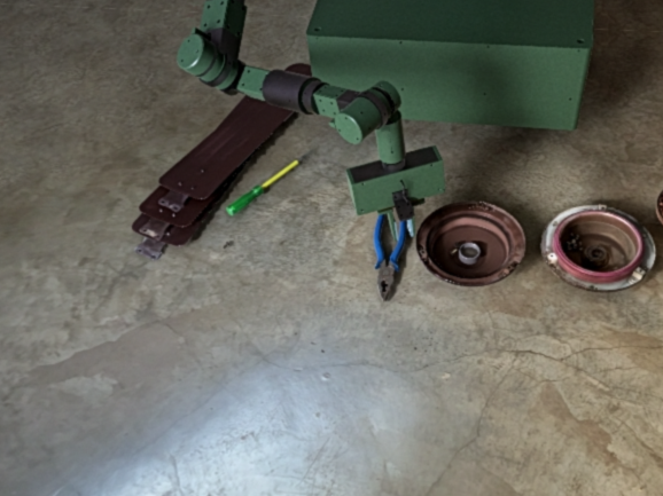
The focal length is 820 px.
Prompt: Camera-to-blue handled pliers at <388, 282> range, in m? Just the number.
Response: 1.46

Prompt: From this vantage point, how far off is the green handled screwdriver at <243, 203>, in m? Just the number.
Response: 1.61

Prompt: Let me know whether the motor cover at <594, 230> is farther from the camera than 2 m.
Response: No

